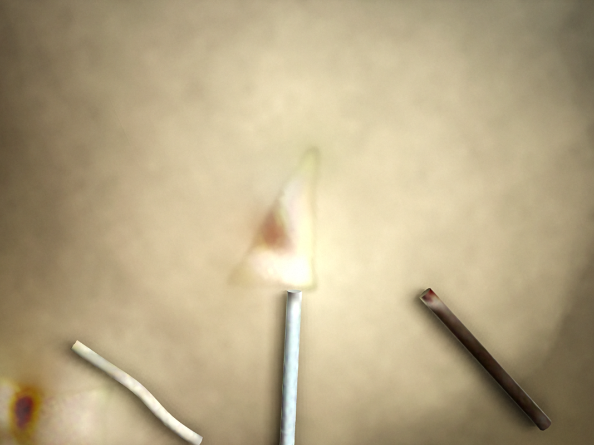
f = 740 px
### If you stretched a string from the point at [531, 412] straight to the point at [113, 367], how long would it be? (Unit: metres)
0.128 metres.

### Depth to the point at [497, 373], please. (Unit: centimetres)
22.1 centimetres.

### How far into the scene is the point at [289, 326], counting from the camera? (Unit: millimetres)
223 millimetres.

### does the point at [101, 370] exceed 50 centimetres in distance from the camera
No.

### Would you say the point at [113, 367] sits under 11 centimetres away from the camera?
No.

